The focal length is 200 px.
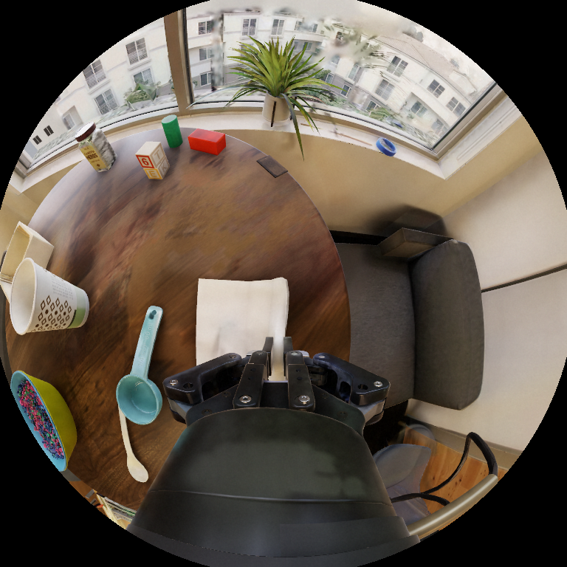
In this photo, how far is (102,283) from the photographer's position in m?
0.208

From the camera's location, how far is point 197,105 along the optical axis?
51.9 centimetres

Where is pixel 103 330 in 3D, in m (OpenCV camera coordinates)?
(-0.250, 0.065, 0.196)

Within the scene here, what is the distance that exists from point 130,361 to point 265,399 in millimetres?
225

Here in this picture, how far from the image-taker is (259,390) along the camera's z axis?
0.286ft

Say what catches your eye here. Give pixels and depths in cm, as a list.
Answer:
- blue scoop [139,395]: 18.5 cm
- off-white spoon [124,430]: 16.3 cm
- spice jar [106,159]: 22.1 cm
- number block [151,150]: 19.9 cm
- red block [215,146]: 25.9 cm
- green cylinder [172,131]: 23.4 cm

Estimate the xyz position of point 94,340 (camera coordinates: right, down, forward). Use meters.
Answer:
(-0.270, 0.082, 0.189)

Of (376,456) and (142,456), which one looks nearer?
(142,456)

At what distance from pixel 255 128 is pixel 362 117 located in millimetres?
495

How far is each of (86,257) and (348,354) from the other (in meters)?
0.423

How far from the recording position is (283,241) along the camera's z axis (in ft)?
0.868

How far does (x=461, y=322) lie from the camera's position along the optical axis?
712mm

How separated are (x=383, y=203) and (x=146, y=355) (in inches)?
48.47

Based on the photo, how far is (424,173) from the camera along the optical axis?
27.53 inches

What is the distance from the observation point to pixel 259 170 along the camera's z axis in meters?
0.285

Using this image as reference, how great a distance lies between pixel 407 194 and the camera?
35.06 inches

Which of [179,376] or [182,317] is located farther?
[182,317]

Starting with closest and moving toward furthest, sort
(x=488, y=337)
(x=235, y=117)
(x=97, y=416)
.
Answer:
(x=97, y=416)
(x=235, y=117)
(x=488, y=337)
